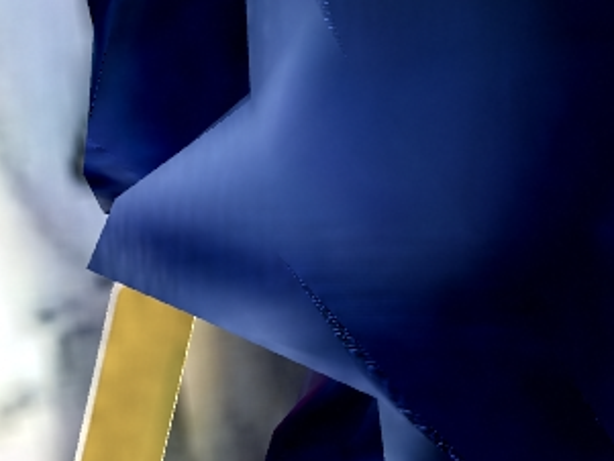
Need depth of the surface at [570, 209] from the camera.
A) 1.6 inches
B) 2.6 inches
A)
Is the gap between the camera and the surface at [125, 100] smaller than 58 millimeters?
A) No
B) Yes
A)
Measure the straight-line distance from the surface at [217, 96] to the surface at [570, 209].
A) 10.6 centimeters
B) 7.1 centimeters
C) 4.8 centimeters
A)
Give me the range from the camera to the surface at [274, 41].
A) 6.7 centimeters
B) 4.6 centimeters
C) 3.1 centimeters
A)
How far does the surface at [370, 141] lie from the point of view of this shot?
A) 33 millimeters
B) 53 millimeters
B)
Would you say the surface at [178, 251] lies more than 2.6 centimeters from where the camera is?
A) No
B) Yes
B)
